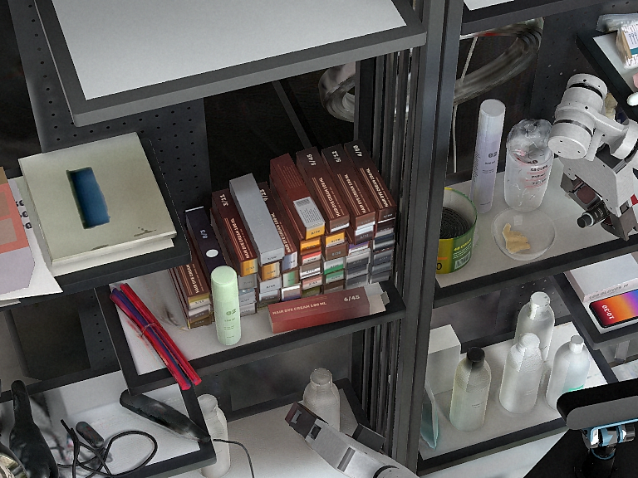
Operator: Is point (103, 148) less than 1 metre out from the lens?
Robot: Nope
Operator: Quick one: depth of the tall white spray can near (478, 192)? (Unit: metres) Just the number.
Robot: 2.60
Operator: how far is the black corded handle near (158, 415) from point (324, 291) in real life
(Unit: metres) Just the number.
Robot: 0.46
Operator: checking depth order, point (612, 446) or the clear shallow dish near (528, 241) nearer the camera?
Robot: point (612, 446)
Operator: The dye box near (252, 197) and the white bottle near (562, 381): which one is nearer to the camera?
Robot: dye box
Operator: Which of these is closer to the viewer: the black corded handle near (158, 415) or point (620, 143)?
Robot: point (620, 143)
